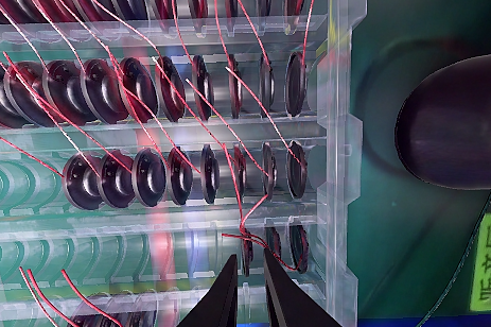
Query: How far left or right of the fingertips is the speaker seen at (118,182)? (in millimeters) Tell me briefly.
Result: From here, 83 mm to the left.
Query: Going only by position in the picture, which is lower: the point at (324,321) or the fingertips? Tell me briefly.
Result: In the picture, the point at (324,321) appears lower than the fingertips.
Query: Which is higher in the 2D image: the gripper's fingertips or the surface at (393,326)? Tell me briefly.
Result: The gripper's fingertips are higher in the 2D image.
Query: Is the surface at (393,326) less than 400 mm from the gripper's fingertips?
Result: Yes.
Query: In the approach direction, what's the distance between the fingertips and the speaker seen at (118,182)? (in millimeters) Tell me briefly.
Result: 29 mm or so.
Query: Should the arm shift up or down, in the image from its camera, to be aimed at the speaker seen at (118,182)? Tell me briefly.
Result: Looks like up.
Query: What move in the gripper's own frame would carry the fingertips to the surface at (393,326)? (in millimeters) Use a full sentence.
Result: Go 137 mm to the right, 116 mm down and 30 mm forward.
